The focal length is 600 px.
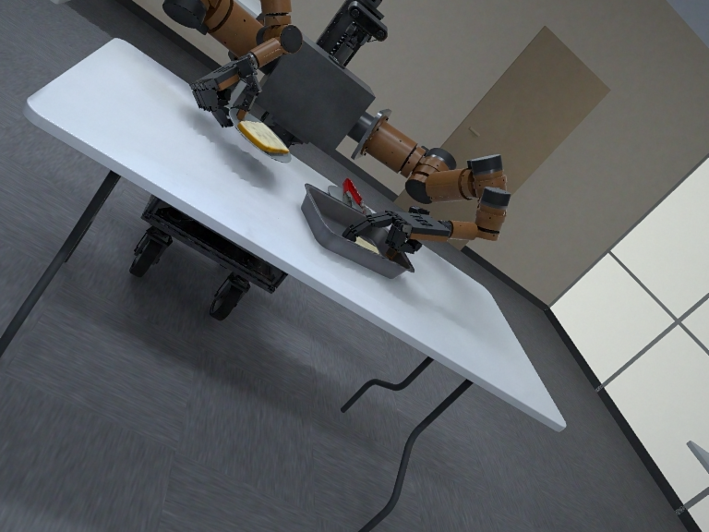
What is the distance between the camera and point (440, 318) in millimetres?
1746

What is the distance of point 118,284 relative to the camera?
2.14 meters

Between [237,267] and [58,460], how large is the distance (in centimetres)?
89.6

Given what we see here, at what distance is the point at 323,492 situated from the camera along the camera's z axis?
2.02m

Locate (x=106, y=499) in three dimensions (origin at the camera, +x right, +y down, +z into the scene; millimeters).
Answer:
(-608, 572, 1480)

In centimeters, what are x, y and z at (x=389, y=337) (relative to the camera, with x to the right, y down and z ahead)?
(19.2, 39.7, 334.9)

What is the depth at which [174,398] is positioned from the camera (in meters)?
1.90

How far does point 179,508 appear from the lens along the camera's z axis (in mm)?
1598

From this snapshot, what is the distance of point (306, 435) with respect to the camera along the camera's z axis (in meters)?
2.20

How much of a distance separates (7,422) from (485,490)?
2.04 meters

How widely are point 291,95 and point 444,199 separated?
63.4 centimetres

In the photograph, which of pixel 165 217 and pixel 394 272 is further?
pixel 165 217

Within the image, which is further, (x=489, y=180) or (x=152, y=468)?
(x=489, y=180)

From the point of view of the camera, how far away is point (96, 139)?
1189mm

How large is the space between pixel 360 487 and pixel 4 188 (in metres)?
1.65

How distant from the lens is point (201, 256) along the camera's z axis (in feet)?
8.76

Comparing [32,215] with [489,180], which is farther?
[32,215]
